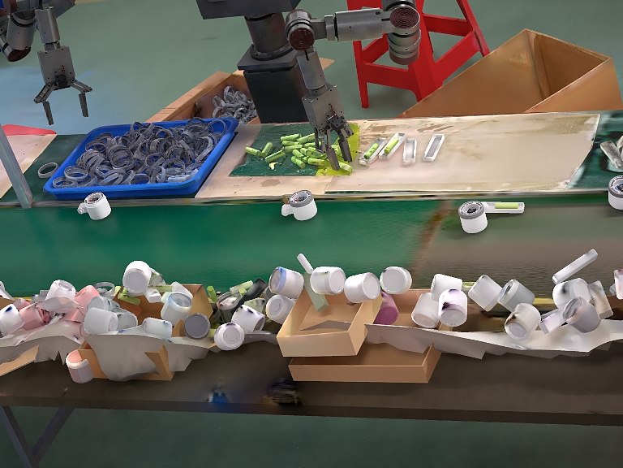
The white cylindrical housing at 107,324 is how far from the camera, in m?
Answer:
3.75
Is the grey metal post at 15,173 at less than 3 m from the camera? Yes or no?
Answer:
No
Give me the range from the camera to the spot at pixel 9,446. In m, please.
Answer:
4.99
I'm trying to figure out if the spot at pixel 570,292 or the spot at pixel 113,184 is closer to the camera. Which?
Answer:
spot at pixel 570,292
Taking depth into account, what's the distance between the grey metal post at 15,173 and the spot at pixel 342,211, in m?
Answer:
0.95
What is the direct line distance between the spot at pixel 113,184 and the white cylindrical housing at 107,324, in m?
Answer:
0.81
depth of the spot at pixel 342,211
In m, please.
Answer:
4.15
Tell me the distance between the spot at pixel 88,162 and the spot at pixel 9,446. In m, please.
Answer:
0.94
